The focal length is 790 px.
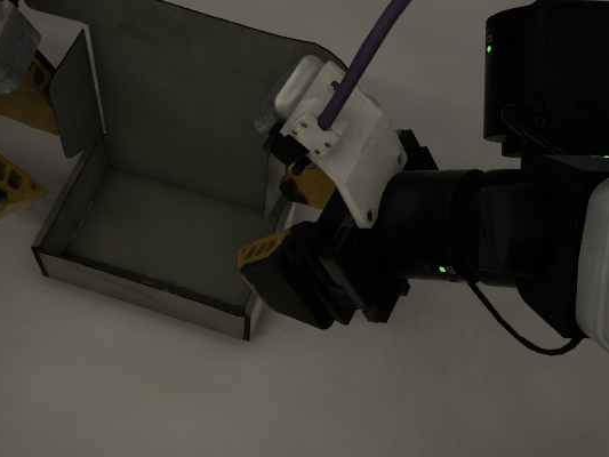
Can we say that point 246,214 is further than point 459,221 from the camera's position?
Yes

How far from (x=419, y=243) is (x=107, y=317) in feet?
0.80

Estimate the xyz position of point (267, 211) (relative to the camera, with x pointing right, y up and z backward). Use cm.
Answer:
(-2.4, 1.1, -50.7)

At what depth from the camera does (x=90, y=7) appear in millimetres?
450

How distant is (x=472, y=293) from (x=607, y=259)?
1.055ft

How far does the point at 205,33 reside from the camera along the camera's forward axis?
436mm

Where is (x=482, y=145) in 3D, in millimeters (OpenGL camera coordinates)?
(141, 66, -627)

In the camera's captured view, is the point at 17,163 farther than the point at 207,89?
Yes

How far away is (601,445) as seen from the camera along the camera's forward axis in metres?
0.51

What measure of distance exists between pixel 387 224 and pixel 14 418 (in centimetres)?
27.1

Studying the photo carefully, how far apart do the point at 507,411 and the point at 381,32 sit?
0.30m

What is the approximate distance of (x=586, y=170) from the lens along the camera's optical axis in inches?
9.99

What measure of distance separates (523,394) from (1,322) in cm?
35.0

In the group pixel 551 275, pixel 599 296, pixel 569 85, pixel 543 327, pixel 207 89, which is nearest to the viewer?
pixel 599 296

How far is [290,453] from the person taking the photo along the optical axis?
49.3cm

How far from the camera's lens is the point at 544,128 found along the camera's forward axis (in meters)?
0.33

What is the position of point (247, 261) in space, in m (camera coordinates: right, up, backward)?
(-0.032, -0.018, -0.434)

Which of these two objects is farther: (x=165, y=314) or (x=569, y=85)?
(x=165, y=314)

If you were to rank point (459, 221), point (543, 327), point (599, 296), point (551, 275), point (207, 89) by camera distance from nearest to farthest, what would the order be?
point (599, 296)
point (551, 275)
point (459, 221)
point (207, 89)
point (543, 327)

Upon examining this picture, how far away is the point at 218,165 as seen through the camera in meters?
0.54

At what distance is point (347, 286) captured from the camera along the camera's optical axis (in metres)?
0.39

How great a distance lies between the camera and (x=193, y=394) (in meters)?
0.51

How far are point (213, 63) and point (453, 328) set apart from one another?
0.24 metres
